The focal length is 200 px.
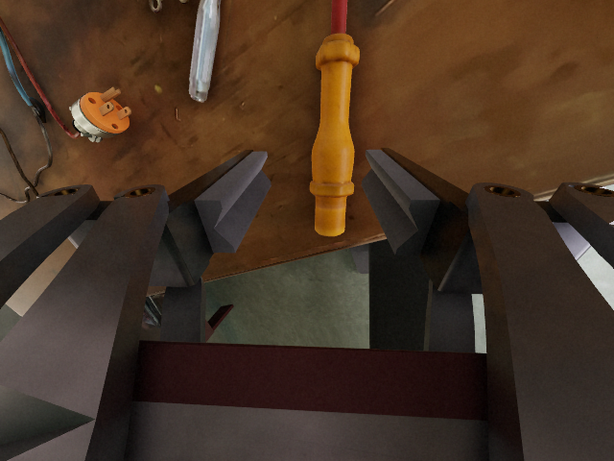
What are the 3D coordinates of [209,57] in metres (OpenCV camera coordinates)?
(-0.069, -0.124, 0.142)

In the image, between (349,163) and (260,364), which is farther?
(349,163)

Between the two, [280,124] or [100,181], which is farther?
[100,181]

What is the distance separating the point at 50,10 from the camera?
168 mm

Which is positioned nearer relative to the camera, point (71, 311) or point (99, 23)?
point (71, 311)

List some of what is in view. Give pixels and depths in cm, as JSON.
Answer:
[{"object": "red wire", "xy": [14, 44], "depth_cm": 18.4}, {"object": "clear screwdriver", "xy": [198, 70], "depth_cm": 14.3}]

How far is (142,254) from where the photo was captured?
0.03 meters

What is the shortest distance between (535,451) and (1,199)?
0.57 m

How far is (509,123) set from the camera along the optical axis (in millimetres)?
119

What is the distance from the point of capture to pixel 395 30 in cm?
11.7

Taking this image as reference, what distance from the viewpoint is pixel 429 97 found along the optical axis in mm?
125

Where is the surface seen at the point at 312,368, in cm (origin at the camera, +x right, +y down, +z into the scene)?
(0.1, 1.3, 1.9)

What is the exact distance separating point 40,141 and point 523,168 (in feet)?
1.53

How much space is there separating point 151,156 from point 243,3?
0.15 meters

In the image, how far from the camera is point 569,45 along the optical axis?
0.10 m

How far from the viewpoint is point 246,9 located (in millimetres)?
132

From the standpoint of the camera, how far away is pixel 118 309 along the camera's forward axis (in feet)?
0.07

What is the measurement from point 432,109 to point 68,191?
172mm
